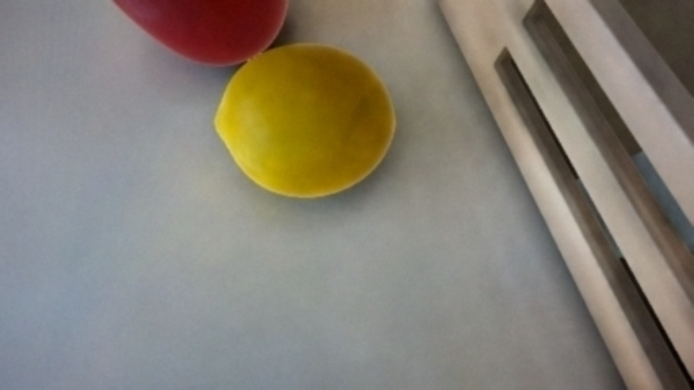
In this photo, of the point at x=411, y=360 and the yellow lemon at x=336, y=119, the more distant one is the point at x=411, y=360.
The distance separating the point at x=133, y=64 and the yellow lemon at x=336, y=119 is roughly 14.0 cm.
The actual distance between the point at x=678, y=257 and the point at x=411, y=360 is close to 8.4 cm.
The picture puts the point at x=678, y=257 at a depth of 7.2 cm.
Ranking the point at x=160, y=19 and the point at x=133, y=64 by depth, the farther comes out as the point at x=133, y=64.
